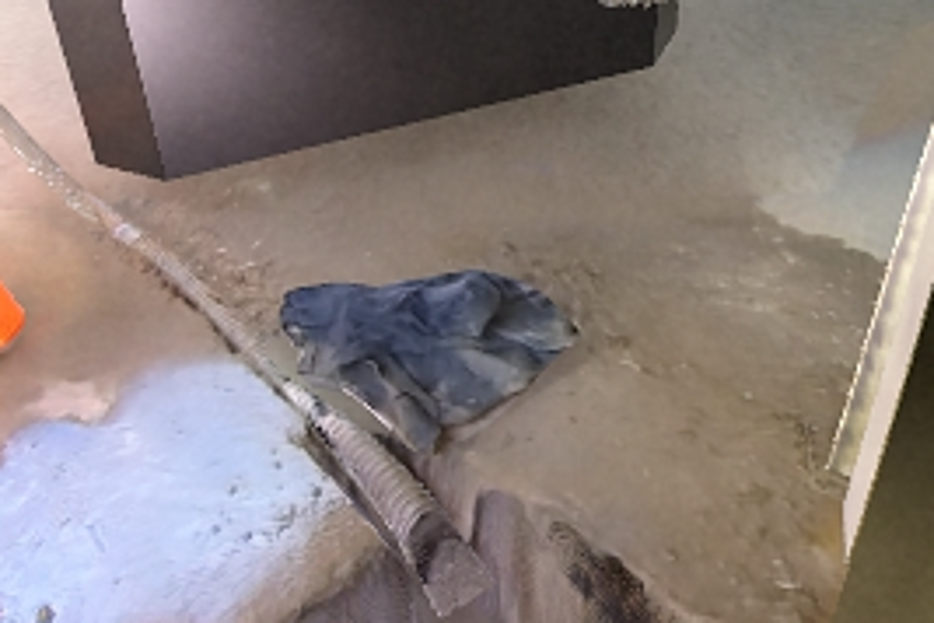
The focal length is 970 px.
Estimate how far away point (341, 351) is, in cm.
70.3
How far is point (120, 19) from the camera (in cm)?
80.1
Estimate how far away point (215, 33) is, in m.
0.82
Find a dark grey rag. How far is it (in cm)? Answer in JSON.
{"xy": [463, 320], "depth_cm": 69.8}
